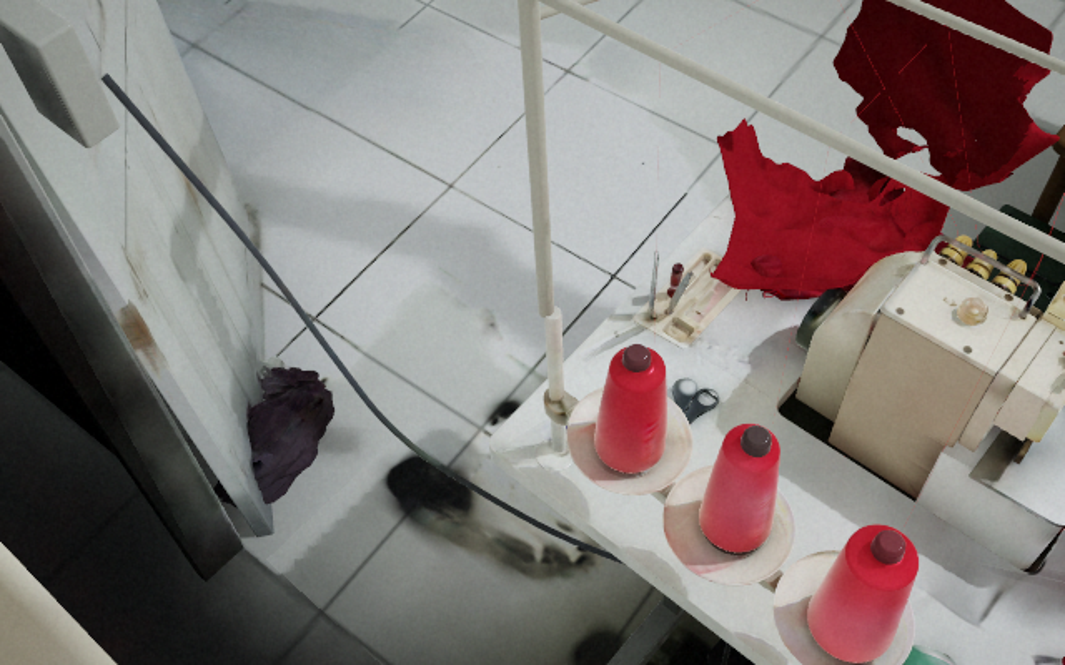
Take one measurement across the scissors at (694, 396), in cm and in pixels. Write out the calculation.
True span ≈ 4.8 cm
Edge pixels: (682, 379), (705, 412)
Span in the image = √((705 − 682)² + (412 − 379)²) = 40 px
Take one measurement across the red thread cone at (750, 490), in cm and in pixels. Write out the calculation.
True span ≈ 6.1 cm
Edge pixels: (709, 479), (776, 498)
Span in the image = √((776 − 709)² + (498 − 479)²) = 70 px
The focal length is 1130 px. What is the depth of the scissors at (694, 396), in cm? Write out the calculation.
Distance = focal length × true span / span in the image = 1130 × 4.8 / 40 = 135.6 cm
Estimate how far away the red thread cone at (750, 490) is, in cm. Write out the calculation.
Distance = focal length × true span / span in the image = 1130 × 6.1 / 70 = 98.5 cm
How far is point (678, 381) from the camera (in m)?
1.300
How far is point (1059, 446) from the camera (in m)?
1.131
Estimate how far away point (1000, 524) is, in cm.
114.9
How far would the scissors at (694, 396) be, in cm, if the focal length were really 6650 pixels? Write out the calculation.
Distance = focal length × true span / span in the image = 6650 × 4.8 / 40 = 798.0 cm
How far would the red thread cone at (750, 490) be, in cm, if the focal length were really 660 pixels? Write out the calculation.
Distance = focal length × true span / span in the image = 660 × 6.1 / 70 = 57.5 cm
